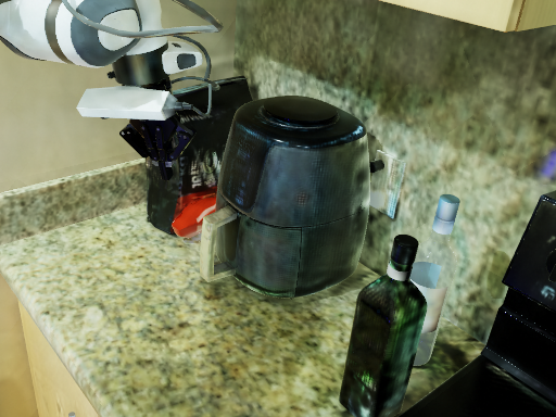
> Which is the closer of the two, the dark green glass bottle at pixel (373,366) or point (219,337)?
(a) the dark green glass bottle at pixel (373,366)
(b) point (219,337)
(a) the dark green glass bottle at pixel (373,366)
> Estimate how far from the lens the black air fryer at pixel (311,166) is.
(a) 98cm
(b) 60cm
(a) 98cm
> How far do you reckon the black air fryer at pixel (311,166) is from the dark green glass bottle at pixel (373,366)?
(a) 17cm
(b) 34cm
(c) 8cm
(b) 34cm
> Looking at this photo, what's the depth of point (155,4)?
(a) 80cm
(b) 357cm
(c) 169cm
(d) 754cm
(a) 80cm
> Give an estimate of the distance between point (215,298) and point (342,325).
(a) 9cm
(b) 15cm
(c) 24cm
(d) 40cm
(c) 24cm
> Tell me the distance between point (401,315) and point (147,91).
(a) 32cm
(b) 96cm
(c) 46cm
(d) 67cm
(c) 46cm
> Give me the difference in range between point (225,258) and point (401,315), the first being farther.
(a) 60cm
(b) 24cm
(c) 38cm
(c) 38cm
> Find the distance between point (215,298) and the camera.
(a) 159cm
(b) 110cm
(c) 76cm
(b) 110cm
